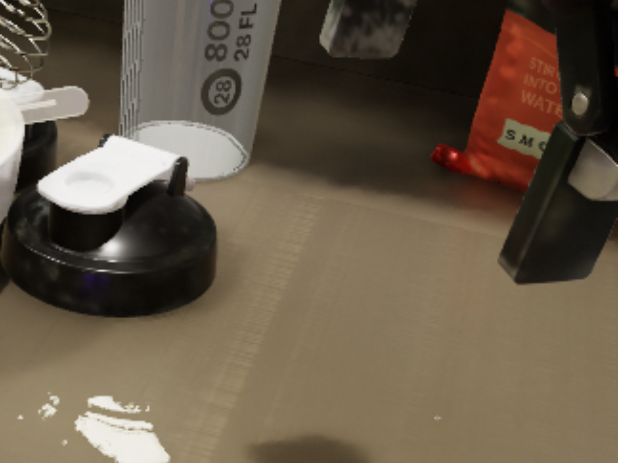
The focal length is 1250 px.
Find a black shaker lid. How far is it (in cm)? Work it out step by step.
Location: (62, 240)
Edge pixels: (15, 199), (216, 262)
Apparent size = √((216 − 15)² + (262 − 199)²) = 211 px
Physical size ≈ 9.4 cm
Distance from the camera = focal length × physical size ÷ apparent size = 1250 × 9.4 ÷ 211 = 55.7 cm
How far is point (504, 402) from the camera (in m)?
0.510
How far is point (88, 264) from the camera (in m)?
0.519
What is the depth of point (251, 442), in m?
0.465
